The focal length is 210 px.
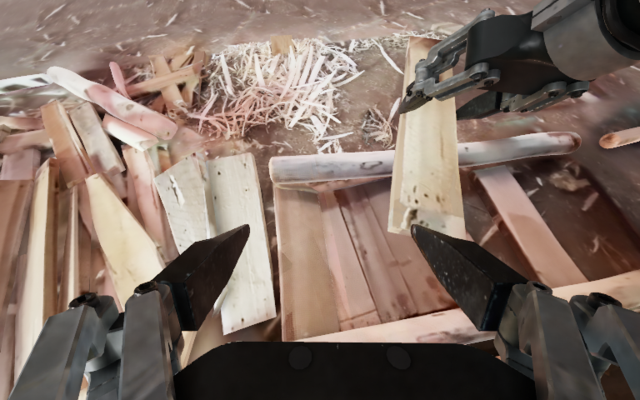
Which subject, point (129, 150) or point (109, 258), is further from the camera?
point (129, 150)

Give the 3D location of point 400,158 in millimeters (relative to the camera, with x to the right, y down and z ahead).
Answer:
(81, -41, 208)

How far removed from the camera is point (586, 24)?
0.095 metres

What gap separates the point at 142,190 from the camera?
1.227 ft

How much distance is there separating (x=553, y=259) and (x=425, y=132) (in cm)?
30.9

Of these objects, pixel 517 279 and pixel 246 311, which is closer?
pixel 517 279

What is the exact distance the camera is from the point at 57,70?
0.492 meters

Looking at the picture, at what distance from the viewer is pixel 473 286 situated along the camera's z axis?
74 mm

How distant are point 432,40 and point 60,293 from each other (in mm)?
640

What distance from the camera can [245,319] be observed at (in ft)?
0.914

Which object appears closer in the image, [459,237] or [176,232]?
[459,237]

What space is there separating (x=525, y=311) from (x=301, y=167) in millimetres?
279

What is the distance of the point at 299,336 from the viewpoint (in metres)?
0.253

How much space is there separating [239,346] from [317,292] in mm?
258

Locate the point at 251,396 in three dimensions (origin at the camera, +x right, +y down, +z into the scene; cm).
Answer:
(-1.2, 3.4, 3.5)

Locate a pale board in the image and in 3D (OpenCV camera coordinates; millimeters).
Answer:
(256,307), at (-87, 146, 282)

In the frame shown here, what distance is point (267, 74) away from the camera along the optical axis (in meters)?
0.516

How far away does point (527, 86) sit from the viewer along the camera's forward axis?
151 mm
